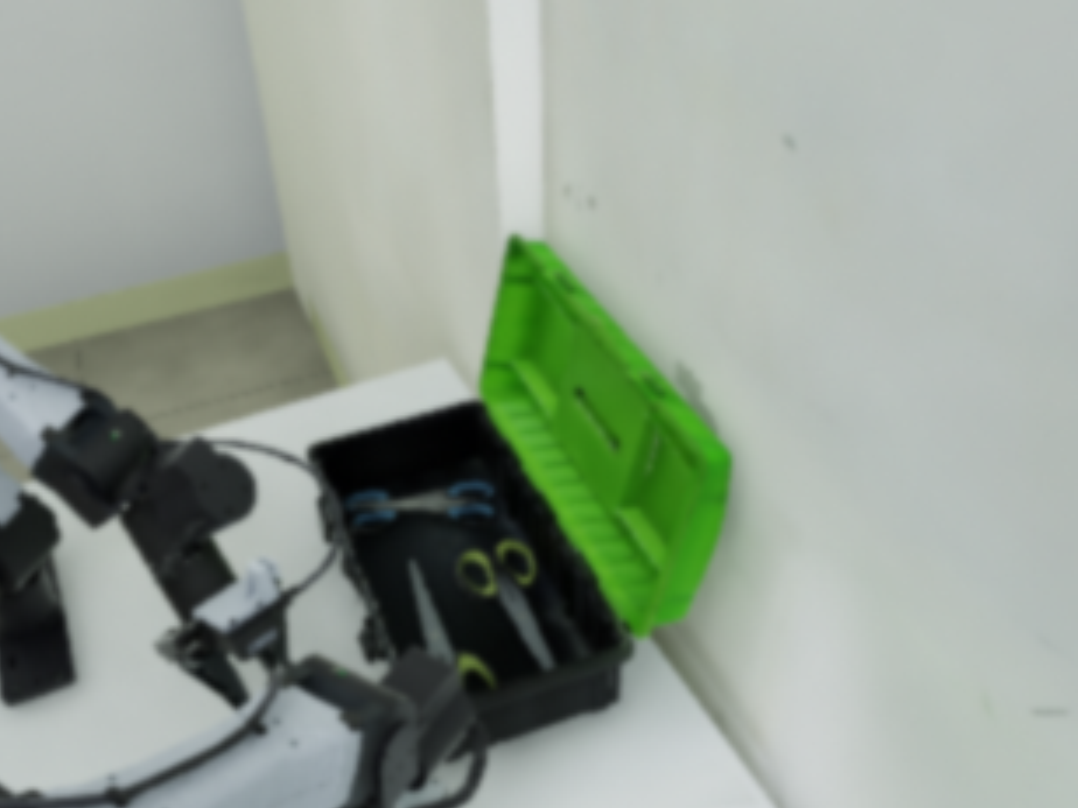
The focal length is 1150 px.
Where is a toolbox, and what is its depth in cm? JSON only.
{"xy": [530, 431], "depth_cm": 118.5}
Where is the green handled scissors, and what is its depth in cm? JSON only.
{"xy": [498, 564], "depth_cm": 114.4}
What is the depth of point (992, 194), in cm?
54.9
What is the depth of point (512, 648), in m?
1.07
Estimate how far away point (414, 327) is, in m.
1.67
